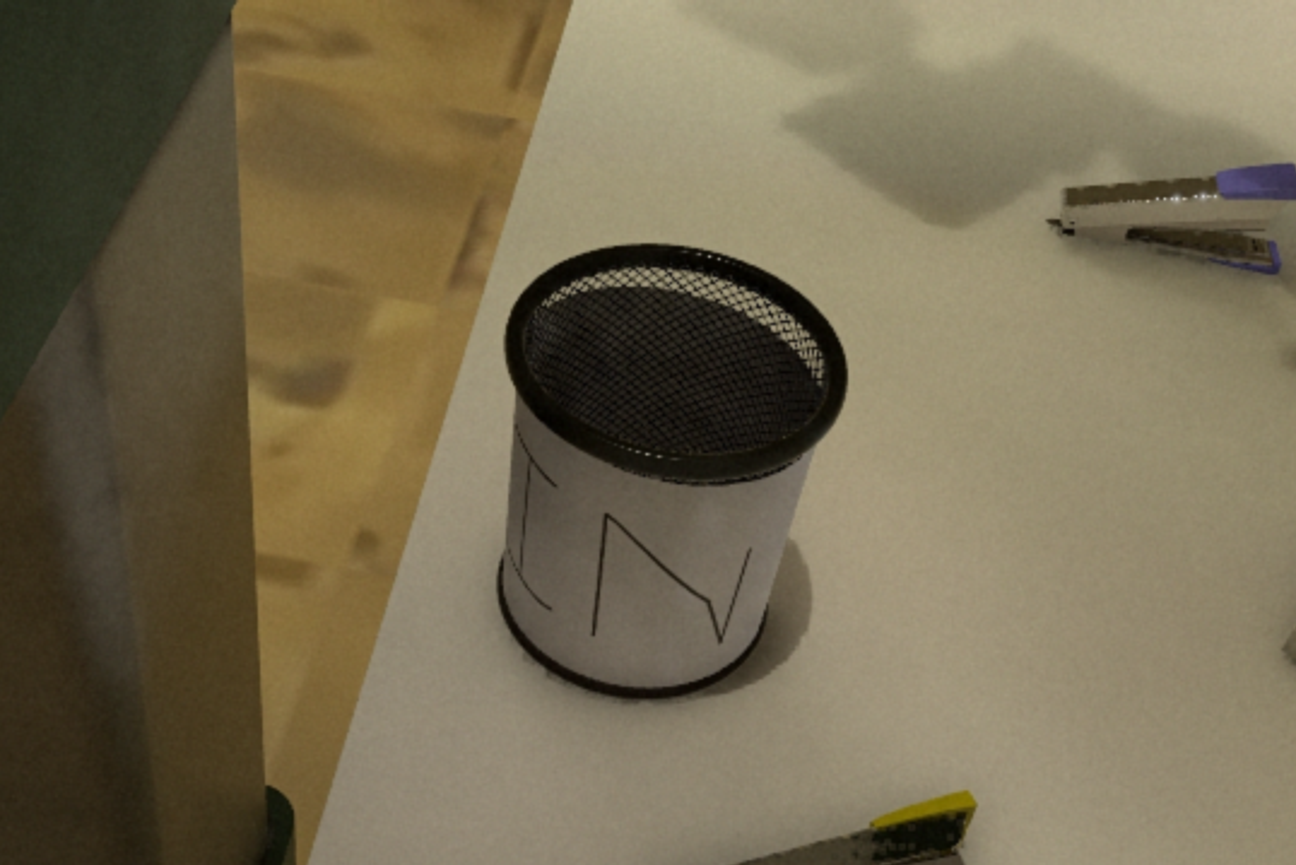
- From the camera, how far is the mesh bin, in centimeters?
- ~41.9 centimetres.
- Looking at this picture, how long is the mesh bin, in centimeters?
- ~12.8 centimetres.
- Does a 10 centimetres opening suffice to grasp the mesh bin across its width? (yes/no)
- Yes.
- Let me know the depth of the purple-tipped stapler at <1249, 198>. In centimeters, please.
- ~65.7 centimetres.
